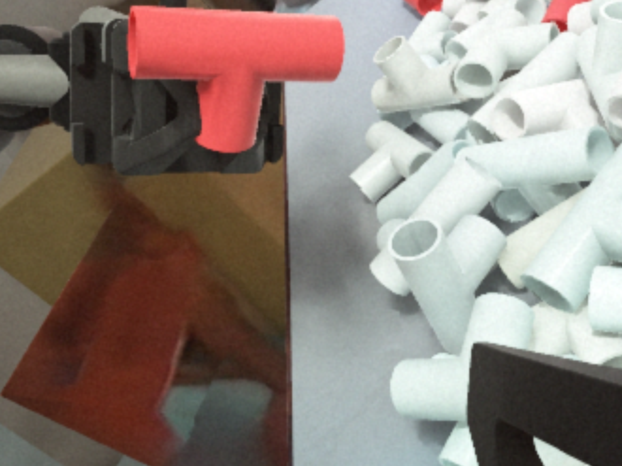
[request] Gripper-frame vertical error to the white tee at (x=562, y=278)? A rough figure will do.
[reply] 5cm down
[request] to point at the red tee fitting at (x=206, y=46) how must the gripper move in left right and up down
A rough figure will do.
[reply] 1cm left; 4cm up
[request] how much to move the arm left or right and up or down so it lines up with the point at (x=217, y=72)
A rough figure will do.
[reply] 1cm left; 3cm up
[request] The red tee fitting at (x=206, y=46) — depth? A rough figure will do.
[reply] 25cm
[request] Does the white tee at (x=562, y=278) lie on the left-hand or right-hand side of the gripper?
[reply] right
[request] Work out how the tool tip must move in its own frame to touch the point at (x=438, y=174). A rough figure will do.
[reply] 10cm right; 4cm down; 28cm forward
